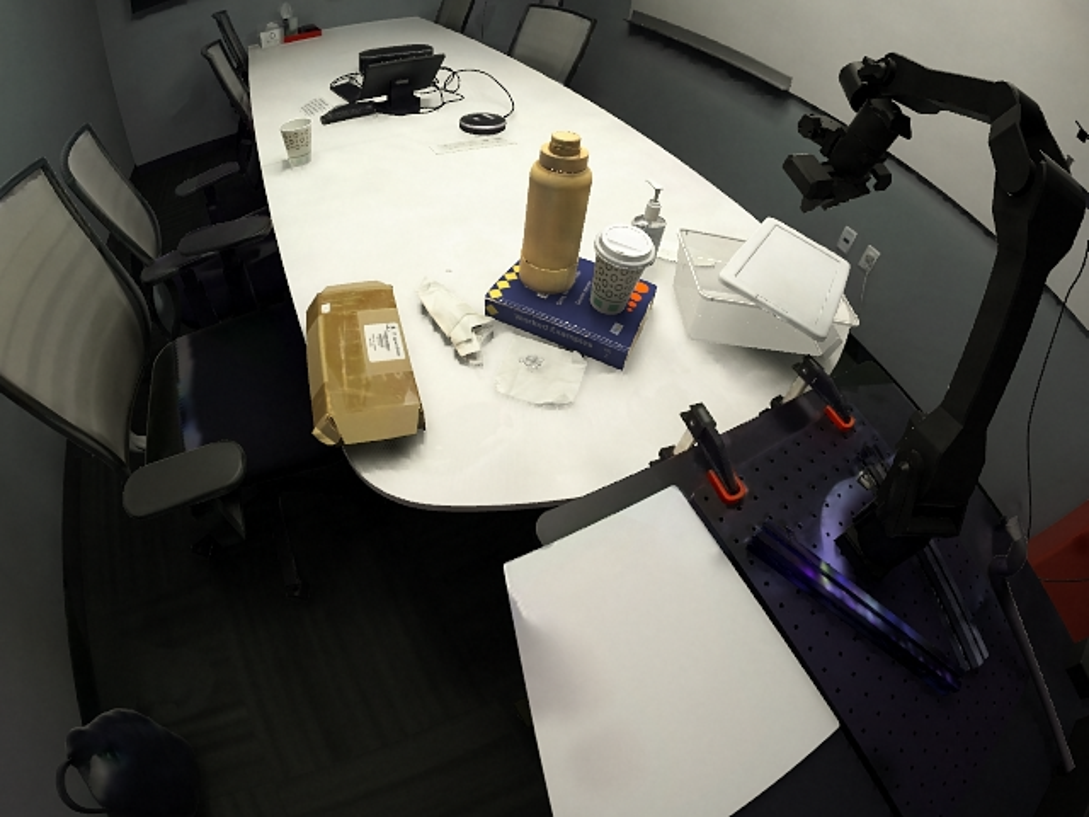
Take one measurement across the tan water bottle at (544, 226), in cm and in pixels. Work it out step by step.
Physical span ~ 8.8 cm
Edge pixels: (524, 224), (583, 232)
Apparent span = sqrt((583 - 524)**2 + (232 - 224)**2) = 60 px
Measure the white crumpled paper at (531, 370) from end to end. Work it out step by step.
Physical span ~ 12.2 cm
Edge pixels: (500, 362), (580, 384)
Apparent span = sqrt((580 - 500)**2 + (384 - 362)**2) = 83 px
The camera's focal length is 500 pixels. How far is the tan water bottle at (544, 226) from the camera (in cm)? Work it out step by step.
Depth = focal length * physical span / apparent span = 500 * 8.8 / 60 = 73.3 cm
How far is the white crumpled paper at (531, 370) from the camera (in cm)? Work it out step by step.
Depth = focal length * physical span / apparent span = 500 * 12.2 / 83 = 73.5 cm
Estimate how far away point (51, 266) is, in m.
0.593
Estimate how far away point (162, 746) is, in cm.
68.3
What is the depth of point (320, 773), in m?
0.892
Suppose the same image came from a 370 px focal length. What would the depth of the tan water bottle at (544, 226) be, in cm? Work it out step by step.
Depth = focal length * physical span / apparent span = 370 * 8.8 / 60 = 54.3 cm
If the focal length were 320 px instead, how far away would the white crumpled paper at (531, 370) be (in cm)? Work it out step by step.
Depth = focal length * physical span / apparent span = 320 * 12.2 / 83 = 47.0 cm
